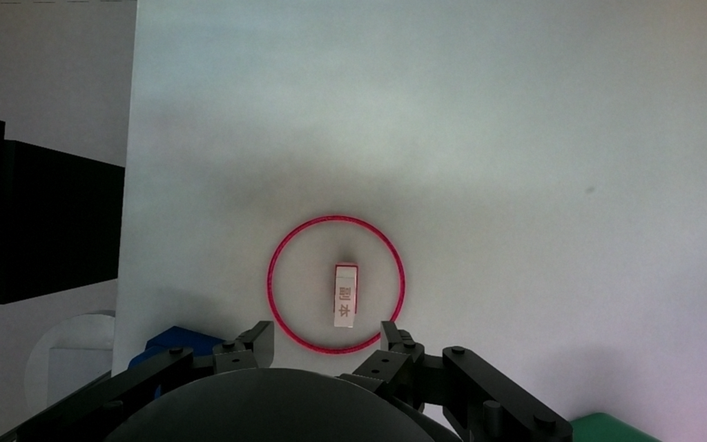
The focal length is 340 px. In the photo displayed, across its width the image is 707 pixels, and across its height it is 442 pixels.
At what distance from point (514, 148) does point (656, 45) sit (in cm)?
15.0

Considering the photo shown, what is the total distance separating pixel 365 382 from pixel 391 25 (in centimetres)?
28.9

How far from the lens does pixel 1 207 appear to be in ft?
0.944

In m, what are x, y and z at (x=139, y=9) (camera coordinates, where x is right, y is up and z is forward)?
(-0.182, 0.180, 0.288)

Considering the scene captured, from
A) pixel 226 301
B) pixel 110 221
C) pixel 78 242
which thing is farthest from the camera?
pixel 110 221

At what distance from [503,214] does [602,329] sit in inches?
5.04

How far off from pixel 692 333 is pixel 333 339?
0.303m

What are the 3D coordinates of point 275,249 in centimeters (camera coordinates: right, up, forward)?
(-6.6, -2.4, 28.6)

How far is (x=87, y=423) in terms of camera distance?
88 millimetres

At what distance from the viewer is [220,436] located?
0.038m

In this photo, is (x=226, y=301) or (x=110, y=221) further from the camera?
(x=110, y=221)

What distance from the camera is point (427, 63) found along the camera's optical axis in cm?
28.8

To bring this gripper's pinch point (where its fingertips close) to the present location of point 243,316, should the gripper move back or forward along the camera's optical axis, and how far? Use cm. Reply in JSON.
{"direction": "forward", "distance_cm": 10.5}

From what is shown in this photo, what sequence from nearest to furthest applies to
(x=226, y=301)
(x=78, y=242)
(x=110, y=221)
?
(x=226, y=301) < (x=78, y=242) < (x=110, y=221)

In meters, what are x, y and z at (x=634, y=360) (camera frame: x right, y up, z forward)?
(0.237, -0.118, 0.285)

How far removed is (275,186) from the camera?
0.939 feet

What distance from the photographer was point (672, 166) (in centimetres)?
28.7

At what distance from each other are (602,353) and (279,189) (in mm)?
306

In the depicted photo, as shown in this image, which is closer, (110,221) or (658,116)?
(658,116)

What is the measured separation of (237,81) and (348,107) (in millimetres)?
97

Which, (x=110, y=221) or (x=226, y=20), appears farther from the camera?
(x=110, y=221)

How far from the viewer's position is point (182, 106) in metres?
0.287

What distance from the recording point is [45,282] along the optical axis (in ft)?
1.066

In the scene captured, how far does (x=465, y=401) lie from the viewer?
12.6cm

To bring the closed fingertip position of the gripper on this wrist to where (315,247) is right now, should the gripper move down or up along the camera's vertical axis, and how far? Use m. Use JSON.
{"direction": "up", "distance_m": 0.041}

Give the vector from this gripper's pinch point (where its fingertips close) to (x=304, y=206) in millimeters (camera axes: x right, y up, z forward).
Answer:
(-28, 76, 106)

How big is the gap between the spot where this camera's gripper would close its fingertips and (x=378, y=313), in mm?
112
